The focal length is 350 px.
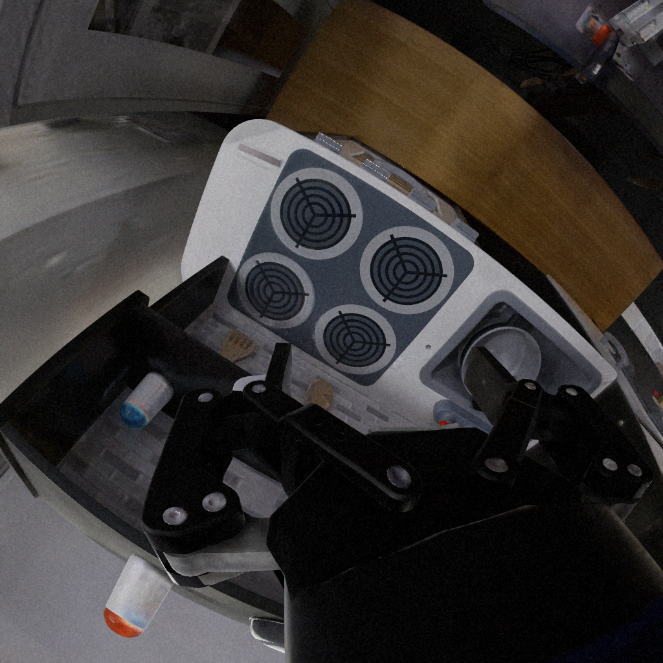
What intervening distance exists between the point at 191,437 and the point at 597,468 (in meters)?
0.115

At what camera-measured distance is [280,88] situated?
0.943 m

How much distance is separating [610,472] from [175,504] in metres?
0.113

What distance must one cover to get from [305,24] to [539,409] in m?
1.150

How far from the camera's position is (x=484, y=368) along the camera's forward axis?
14.4 cm

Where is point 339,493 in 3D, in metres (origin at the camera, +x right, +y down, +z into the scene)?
(0.002, 0.037, 0.074)

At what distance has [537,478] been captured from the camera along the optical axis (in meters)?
0.075

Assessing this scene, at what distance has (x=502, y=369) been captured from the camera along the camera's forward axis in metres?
0.135

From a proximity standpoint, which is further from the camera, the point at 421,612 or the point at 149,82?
the point at 149,82

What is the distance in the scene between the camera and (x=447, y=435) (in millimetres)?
95

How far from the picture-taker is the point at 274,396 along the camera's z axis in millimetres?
106

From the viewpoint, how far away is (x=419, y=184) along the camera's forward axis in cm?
46.1

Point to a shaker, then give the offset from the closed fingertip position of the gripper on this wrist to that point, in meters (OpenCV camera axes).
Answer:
(126, 603), offset (-0.150, 0.158, -0.032)

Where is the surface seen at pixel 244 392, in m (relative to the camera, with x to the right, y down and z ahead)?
(-0.028, 0.020, 0.108)

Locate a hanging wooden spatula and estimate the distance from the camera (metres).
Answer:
(245, 348), 0.469 metres

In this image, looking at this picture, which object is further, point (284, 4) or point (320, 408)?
point (284, 4)

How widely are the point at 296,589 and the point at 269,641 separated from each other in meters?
0.189

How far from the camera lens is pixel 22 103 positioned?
0.257m

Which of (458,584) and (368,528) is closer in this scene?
(458,584)
